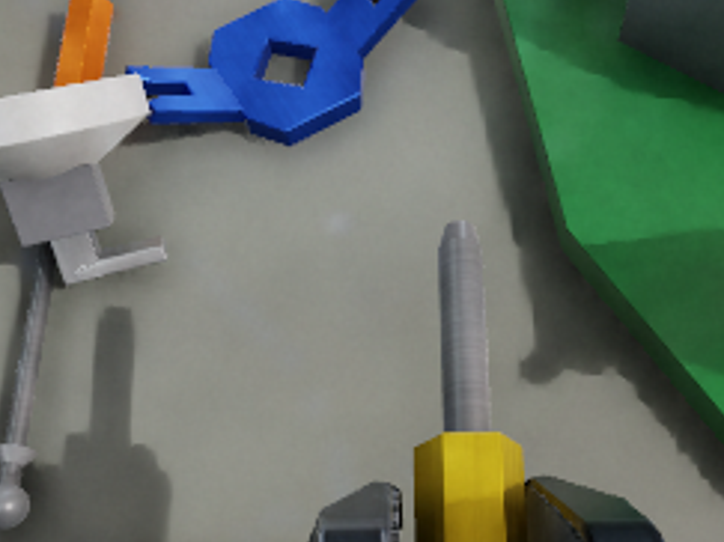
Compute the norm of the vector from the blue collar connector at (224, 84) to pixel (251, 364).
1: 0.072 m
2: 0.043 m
1
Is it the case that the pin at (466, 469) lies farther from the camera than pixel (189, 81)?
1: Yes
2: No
2
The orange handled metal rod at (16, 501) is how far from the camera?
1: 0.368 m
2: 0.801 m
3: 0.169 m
3
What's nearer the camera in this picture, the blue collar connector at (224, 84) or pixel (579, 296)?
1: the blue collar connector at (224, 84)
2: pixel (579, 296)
2
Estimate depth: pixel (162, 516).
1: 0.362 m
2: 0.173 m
2
